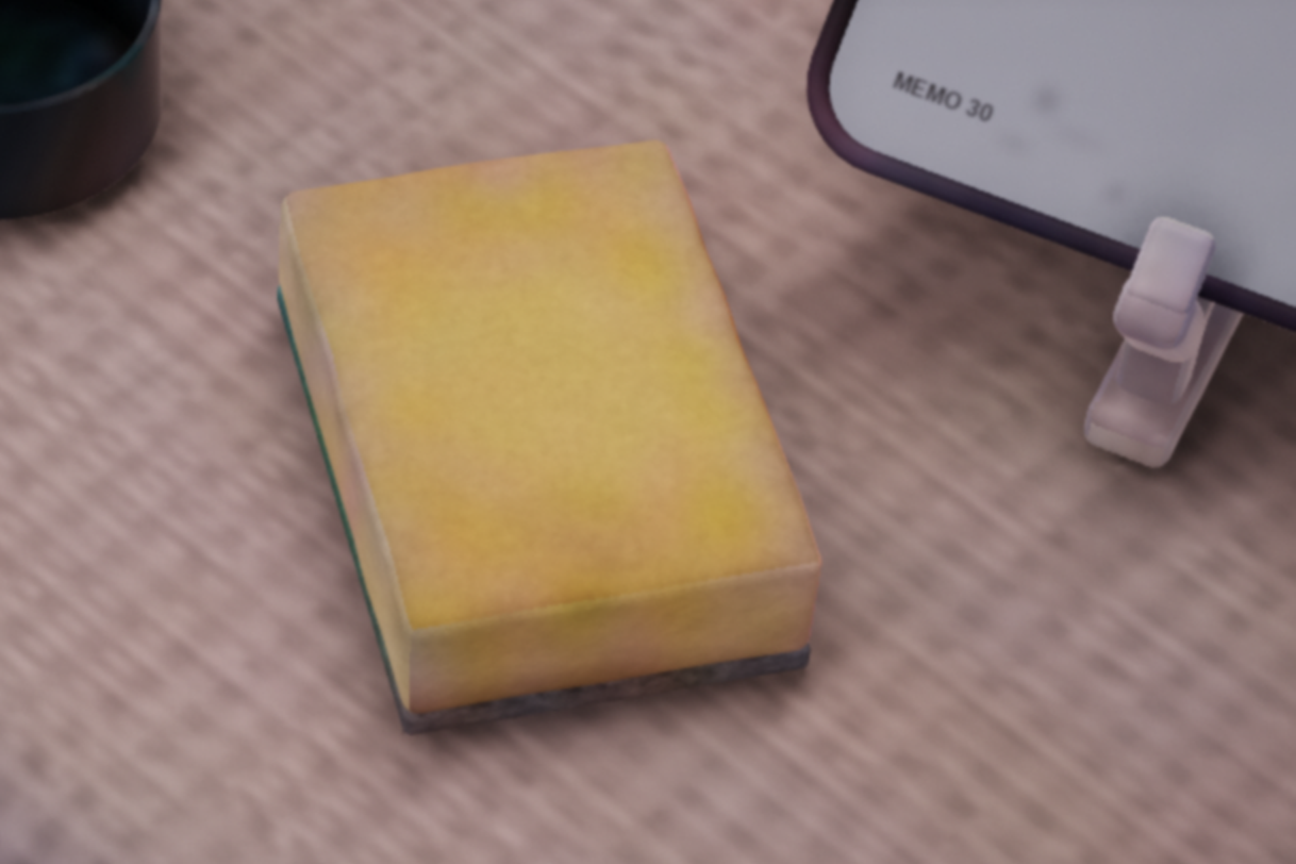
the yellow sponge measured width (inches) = 2.9
